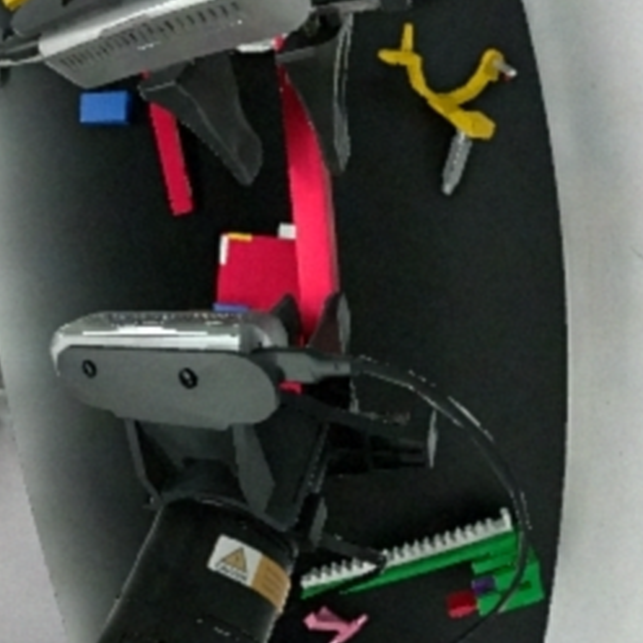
Q: Compute the depth of point column 480, row 514 in camera coordinates. Use centimetres. Number only.
A: 59.1
Q: Estimate the camera's range to point column 187, row 164. Use centimetres. Number only.
A: 52.8
Q: Say the depth of point column 359, row 128. Use centimetres. Number only.
A: 53.0
Q: Out of point column 348, row 242 and point column 315, row 403, which is closer in?
A: point column 315, row 403
Q: Tell me how far into the scene point column 509, row 343 sits, measured from the camera. Use centimetres. Number only.
A: 56.6
Q: Please tell me the depth of point column 234, row 403 as seen from the camera. Use centimetres. Number only.
A: 17.1
Q: Estimate the true distance between point column 509, row 343 and point column 234, row 403. Use centimetres. Number only.
A: 44.9
